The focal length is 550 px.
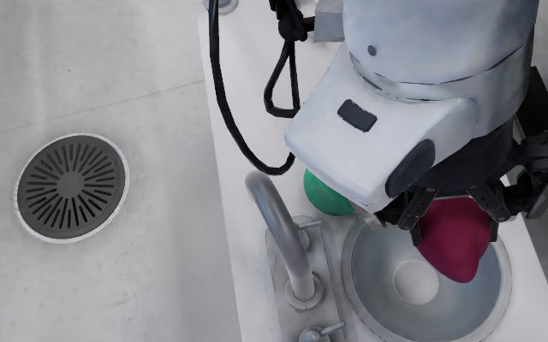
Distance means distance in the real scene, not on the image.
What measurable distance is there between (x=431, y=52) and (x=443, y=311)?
42.1 cm

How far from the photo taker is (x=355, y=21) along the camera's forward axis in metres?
0.245

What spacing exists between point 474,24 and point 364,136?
0.226 ft

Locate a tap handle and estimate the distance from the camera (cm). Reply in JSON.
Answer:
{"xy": [308, 335], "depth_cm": 47.3}

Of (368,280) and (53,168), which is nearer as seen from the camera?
(368,280)

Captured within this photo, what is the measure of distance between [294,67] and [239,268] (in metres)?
0.256

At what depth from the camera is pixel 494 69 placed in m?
0.237

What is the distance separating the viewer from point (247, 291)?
22.10 inches

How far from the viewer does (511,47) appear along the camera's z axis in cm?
23.4

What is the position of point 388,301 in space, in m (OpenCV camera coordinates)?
(0.123, 0.140, 0.595)

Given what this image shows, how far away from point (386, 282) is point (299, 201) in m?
0.132

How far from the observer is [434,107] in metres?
0.248

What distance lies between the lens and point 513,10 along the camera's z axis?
0.224 meters

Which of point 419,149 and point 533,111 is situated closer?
point 419,149

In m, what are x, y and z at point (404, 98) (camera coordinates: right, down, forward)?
(0.060, -0.033, 0.254)

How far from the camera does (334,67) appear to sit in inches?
11.13

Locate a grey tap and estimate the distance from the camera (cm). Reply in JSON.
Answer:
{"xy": [281, 216], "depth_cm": 41.7}

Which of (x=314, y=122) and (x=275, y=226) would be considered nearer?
(x=314, y=122)

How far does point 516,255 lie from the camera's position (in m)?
0.549
